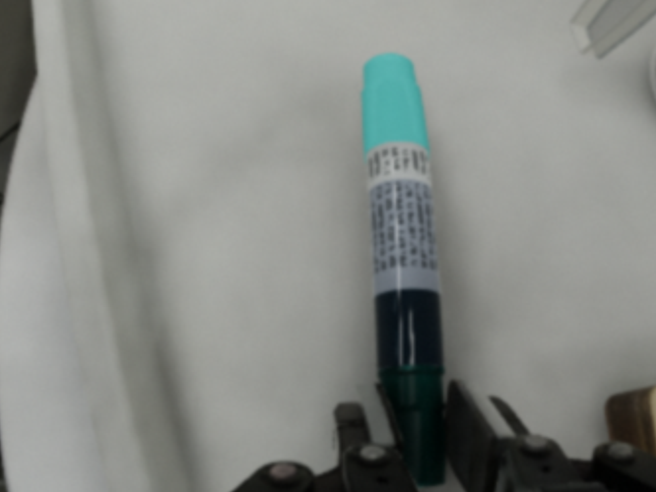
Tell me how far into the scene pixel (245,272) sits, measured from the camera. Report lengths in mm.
Roughly 196 mm.
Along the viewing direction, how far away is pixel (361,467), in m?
I'd estimate 0.112 m.
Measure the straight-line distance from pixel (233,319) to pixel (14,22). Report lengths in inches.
Close to 50.4 in.
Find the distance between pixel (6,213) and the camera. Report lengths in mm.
Somewhere near 206 mm.
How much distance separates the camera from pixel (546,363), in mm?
Around 190 mm.
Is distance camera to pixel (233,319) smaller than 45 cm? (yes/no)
yes
